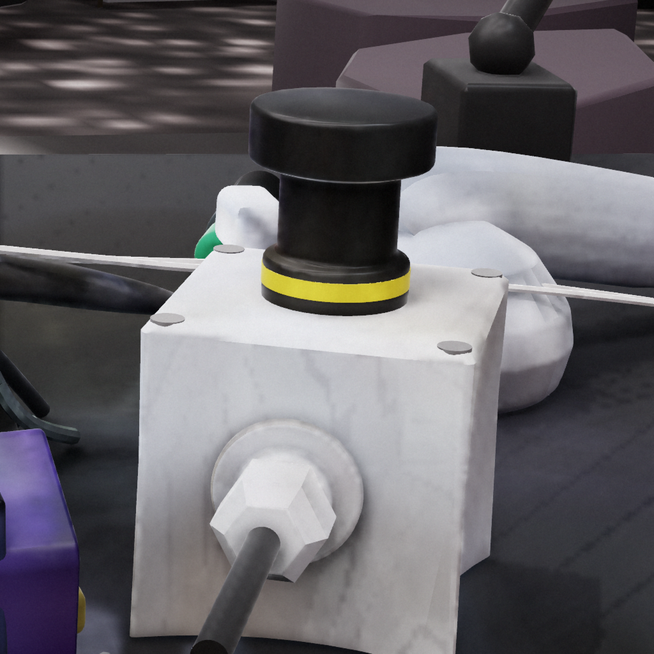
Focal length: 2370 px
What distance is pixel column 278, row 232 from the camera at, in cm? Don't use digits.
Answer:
fifty-one centimetres
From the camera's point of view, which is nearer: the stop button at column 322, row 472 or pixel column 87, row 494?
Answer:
the stop button at column 322, row 472
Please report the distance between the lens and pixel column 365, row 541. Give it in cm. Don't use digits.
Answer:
fifty centimetres
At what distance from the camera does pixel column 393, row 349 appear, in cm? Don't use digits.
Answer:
forty-eight centimetres
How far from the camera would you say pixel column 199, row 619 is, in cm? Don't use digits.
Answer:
fifty-one centimetres
